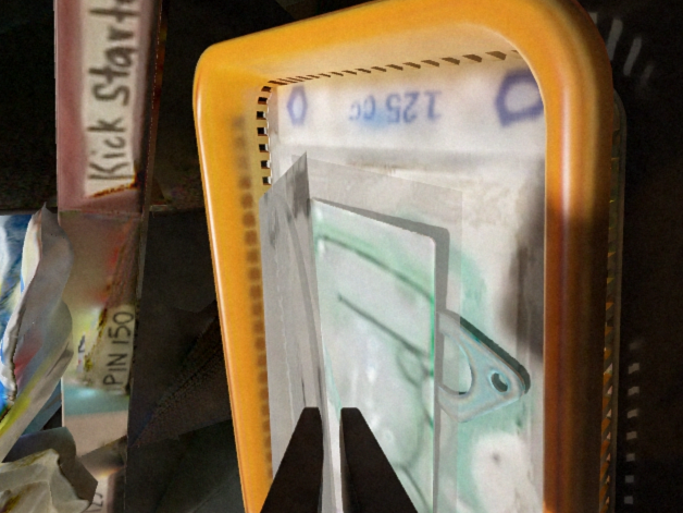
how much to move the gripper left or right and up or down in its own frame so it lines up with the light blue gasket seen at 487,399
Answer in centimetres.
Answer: Aligning the claw with the light blue gasket seen at 487,399 in the gripper's frame takes 5.4 cm to the right and 3.6 cm down.
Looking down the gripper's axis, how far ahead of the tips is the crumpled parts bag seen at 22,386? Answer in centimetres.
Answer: Approximately 8.5 cm.
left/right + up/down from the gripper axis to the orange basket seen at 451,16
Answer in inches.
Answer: Move 1.1 in to the right and 3.1 in up.
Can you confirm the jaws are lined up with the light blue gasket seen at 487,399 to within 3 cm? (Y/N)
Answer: N
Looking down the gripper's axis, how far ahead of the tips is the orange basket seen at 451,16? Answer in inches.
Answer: Looks like 1.9 in.
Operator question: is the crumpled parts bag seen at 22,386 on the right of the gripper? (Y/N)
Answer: N
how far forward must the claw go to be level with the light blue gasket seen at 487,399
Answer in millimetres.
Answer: 37 mm or so.
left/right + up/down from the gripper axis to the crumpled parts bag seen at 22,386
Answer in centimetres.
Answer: In the tool frame, pointing the fingers straight at the crumpled parts bag seen at 22,386 calls for a shift of 12.9 cm to the left and 8.5 cm down.
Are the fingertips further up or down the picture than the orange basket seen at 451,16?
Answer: The fingertips are further down in the picture.
